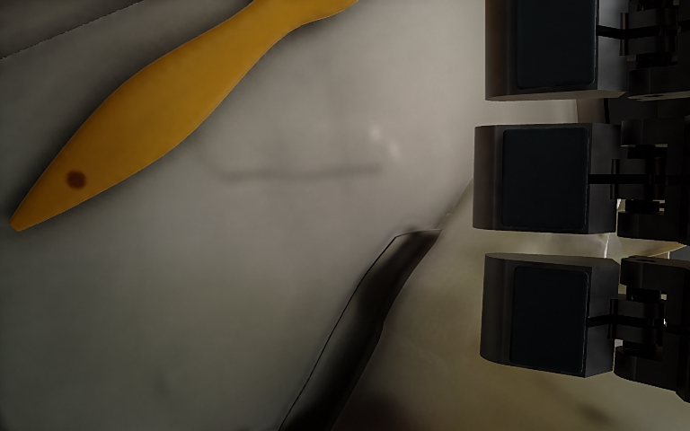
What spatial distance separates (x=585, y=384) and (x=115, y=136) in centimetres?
15.2

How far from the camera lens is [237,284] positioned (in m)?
0.185

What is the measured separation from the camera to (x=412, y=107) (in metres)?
0.212

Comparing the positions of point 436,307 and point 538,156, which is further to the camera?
point 436,307

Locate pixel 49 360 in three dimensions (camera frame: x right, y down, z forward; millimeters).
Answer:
(-80, 39, 156)

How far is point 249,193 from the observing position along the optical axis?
0.180 m

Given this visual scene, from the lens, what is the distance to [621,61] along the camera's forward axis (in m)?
0.125

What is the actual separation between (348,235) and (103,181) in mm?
89

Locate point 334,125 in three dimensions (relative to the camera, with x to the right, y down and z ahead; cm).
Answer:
(-0.3, -3.0, 19.3)

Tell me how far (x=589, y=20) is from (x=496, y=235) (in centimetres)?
10.5

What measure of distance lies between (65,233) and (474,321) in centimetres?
12.9

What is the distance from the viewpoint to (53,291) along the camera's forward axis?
153 millimetres

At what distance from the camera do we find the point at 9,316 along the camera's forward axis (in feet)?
0.485

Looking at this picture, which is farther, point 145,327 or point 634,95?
point 145,327

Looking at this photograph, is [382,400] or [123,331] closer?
[123,331]

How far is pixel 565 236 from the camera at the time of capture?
0.202 meters

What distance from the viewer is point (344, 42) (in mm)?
188

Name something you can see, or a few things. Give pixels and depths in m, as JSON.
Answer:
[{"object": "yellow brush", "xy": [153, 117], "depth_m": 0.148}]
